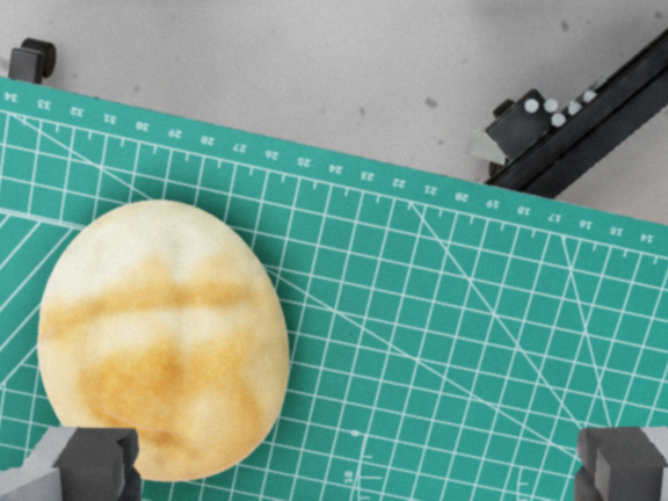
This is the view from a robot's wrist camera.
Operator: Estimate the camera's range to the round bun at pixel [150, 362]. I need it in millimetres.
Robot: about 227mm
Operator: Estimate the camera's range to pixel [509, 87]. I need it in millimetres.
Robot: about 1018mm
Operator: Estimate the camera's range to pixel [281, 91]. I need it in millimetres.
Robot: about 1018mm
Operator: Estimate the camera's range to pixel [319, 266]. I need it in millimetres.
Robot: about 270mm
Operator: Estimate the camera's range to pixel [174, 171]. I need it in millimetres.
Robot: about 262mm
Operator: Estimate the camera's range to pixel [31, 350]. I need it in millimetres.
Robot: about 277mm
